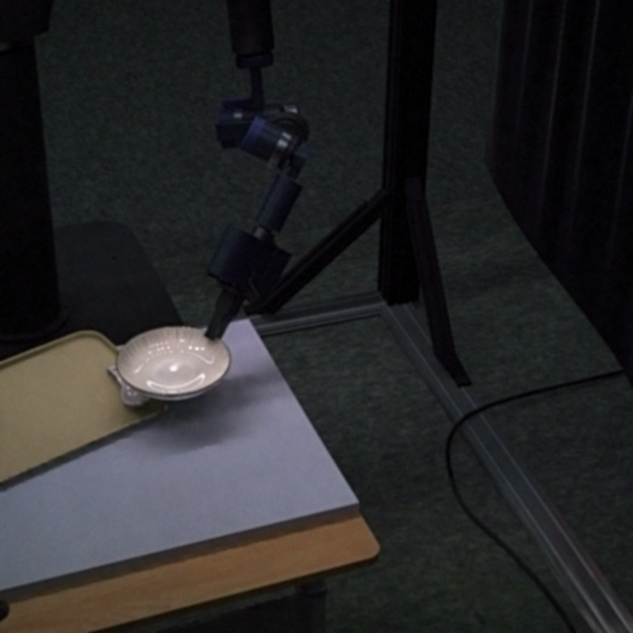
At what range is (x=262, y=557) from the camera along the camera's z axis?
7.564ft

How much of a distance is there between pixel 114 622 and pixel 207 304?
5.628 feet

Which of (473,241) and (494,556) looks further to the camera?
(473,241)

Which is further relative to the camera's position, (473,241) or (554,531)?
(473,241)

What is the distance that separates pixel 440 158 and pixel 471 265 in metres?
0.54

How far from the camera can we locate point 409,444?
343.5 cm

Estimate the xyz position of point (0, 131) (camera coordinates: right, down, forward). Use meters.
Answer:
(-0.544, -0.319, 2.765)

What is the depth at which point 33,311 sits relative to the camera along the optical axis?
2993 mm

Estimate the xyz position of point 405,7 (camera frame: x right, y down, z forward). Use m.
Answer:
(0.186, -0.650, 3.376)

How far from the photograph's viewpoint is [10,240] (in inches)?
113.89

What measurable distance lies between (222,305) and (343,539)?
45.0 cm

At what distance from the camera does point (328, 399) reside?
3.56 meters

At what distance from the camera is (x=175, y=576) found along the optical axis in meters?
2.27

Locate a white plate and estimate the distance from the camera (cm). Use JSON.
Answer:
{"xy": [142, 365], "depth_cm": 254.5}

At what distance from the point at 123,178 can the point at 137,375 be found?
188.3cm

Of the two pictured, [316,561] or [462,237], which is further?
[462,237]

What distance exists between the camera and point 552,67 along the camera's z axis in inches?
150.92

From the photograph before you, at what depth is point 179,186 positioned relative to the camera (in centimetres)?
430.2
